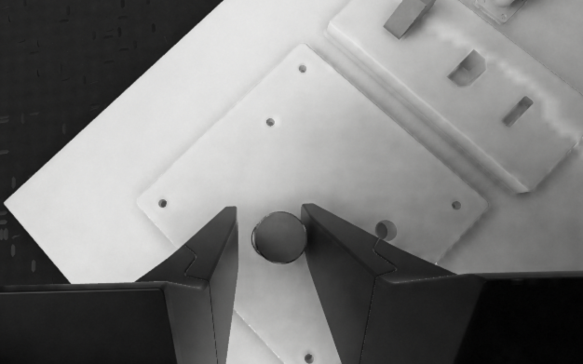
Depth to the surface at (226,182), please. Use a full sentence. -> The camera sees the surface at (226,182) at a depth of 13.7 cm.
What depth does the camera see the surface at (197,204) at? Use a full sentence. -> The estimated depth of the surface at (197,204) from the camera is 13.3 cm.
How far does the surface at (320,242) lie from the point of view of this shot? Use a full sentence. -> Judging by eye, the surface at (320,242) is 9.0 cm from the camera.
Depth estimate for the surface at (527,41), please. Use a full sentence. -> Judging by eye, the surface at (527,41) is 18.1 cm from the camera.
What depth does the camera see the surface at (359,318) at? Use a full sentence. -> The range from the camera to the surface at (359,318) is 7.2 cm.
